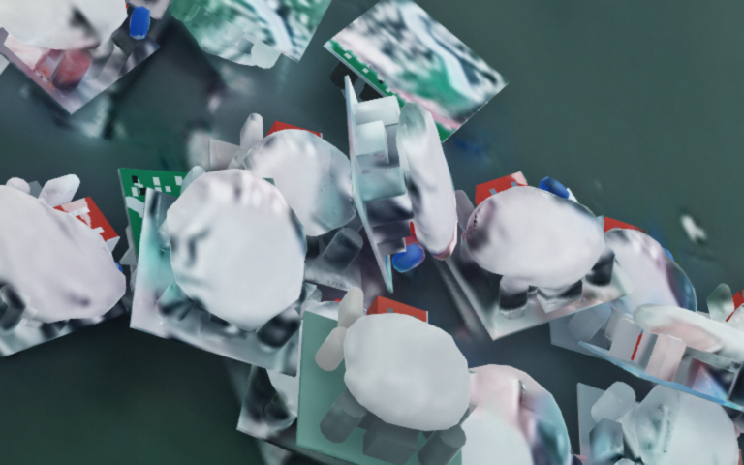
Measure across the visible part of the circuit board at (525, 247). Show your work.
True size ≈ 4.6 cm
Edge pixels: (452, 273), (604, 221)
Size in pixels = √((604 − 452)² + (273 − 221)²) = 161 px
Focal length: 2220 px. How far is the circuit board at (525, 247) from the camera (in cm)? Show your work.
Distance from the camera = focal length × true size / size in pixels = 2220 × 4.6 / 161 = 63.4 cm
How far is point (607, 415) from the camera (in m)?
0.62
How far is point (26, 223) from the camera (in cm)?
55.8
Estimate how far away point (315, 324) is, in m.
0.57
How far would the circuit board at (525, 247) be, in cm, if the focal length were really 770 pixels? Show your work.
Distance from the camera = focal length × true size / size in pixels = 770 × 4.6 / 161 = 22.0 cm
